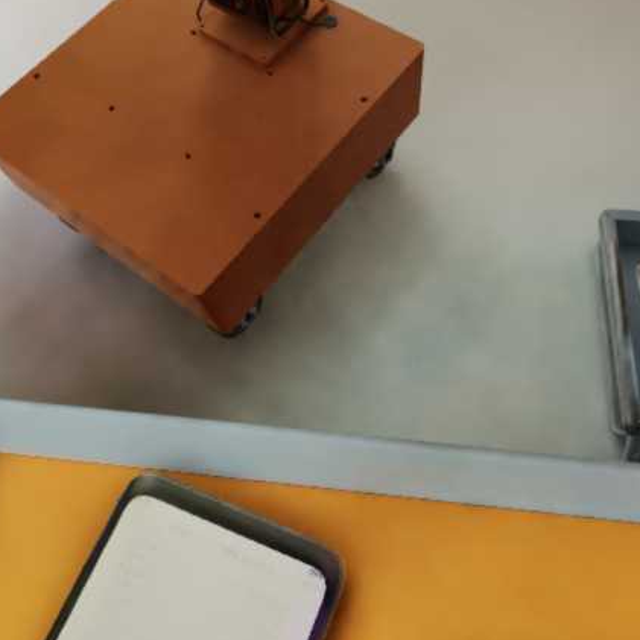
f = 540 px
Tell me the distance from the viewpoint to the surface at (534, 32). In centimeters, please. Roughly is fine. 142
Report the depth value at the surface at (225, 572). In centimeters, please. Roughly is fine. 17
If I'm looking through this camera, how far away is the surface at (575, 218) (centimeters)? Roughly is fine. 119
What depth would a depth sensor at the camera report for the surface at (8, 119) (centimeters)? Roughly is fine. 102
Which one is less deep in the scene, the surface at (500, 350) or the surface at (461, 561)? surface at (461, 561)
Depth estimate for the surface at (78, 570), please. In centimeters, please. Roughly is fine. 18
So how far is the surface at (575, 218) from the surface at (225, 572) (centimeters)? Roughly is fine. 122
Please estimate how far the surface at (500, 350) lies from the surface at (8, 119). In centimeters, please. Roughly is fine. 101
